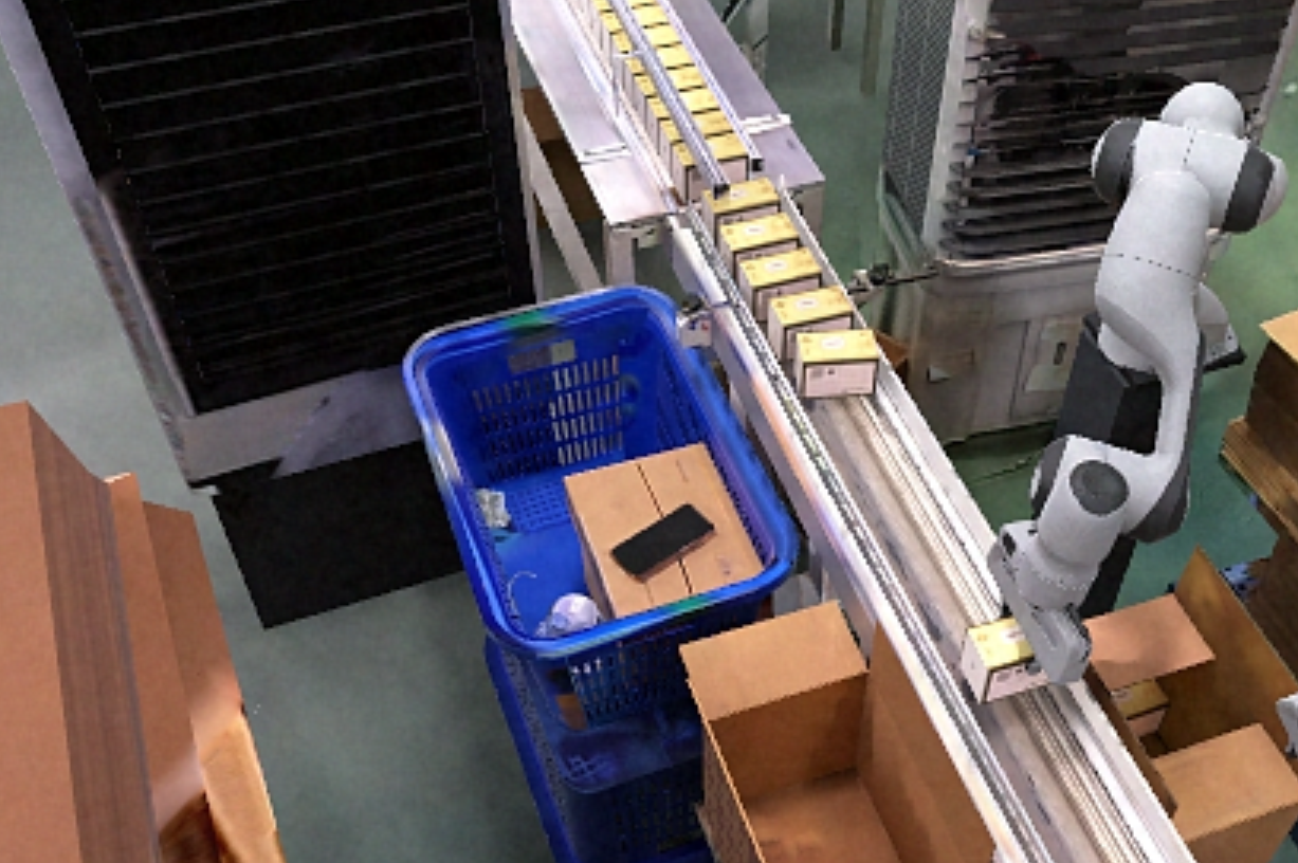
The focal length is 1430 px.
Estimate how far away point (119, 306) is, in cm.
224.6
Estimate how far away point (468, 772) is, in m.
2.737
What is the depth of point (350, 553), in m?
2.859
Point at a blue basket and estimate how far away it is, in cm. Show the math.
Location: (655, 407)
Edge pixels: (547, 301), (681, 701)
Apparent span = √((681 − 547)² + (701 − 301)²) = 422 px
True span ≈ 74.5 cm
Depth = focal length × true span / apparent span = 1430 × 74.5 / 422 = 252.5 cm
